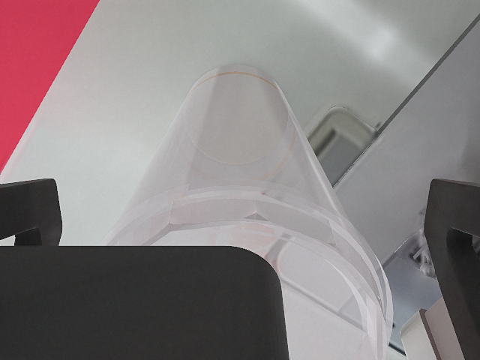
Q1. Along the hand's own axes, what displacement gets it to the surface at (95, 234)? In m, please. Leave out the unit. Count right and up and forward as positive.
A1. -0.088, -0.111, 0.173

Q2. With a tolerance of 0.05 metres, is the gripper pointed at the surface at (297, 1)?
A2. yes

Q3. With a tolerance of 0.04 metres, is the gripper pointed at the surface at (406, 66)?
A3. no

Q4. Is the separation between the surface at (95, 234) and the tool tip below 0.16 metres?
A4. no

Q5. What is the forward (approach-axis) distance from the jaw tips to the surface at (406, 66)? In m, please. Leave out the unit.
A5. 0.174

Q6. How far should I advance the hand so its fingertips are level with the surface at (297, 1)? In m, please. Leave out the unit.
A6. 0.174

